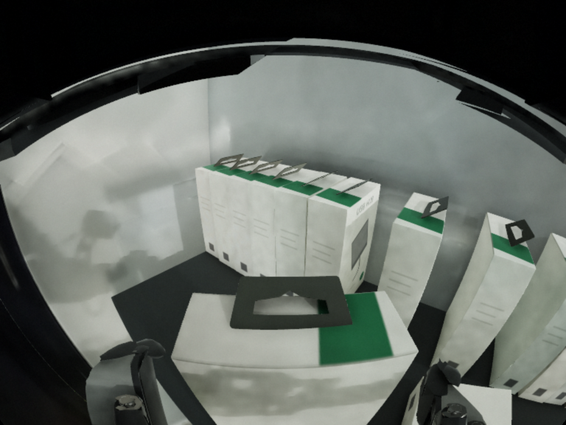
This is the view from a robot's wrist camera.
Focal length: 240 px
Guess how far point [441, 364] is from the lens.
Close to 8.0 cm.
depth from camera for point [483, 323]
14.7 cm or so.
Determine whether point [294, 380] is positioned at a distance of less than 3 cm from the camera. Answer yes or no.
No
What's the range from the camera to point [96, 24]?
2.1 cm.
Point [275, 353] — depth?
Around 8.2 cm.
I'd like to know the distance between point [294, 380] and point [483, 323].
roughly 18.9 cm
